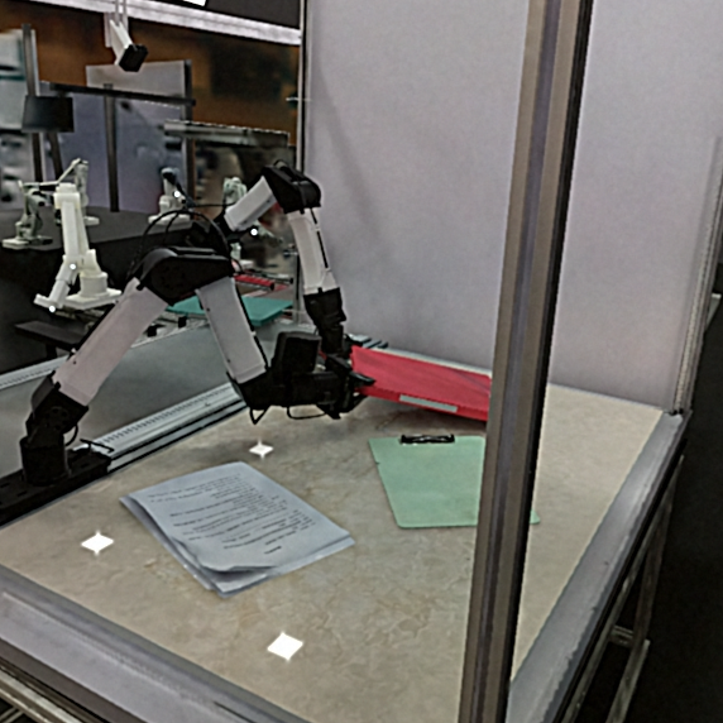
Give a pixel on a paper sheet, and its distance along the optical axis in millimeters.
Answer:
(152, 527), 1071 millimeters

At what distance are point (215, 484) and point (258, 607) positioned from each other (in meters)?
0.31

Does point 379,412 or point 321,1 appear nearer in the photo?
point 379,412

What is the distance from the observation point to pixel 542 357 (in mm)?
494

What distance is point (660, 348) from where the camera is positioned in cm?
162.3

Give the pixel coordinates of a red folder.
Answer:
(402, 374)

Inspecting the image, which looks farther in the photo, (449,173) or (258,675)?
(449,173)

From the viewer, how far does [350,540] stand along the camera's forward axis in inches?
41.75

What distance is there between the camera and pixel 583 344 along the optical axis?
1709 mm

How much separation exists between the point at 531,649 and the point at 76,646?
52.1 centimetres

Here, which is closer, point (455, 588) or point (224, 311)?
point (455, 588)

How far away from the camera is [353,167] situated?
190.7 centimetres

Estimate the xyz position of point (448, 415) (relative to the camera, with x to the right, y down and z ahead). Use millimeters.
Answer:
(175, 108, 1517)

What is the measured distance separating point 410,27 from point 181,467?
1149 millimetres

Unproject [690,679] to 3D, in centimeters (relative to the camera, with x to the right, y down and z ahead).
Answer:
(83.7, 80.8, 191.6)

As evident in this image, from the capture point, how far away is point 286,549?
1027 millimetres

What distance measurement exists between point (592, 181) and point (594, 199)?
38mm

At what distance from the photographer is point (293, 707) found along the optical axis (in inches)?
30.32

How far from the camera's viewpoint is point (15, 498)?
42.82 inches
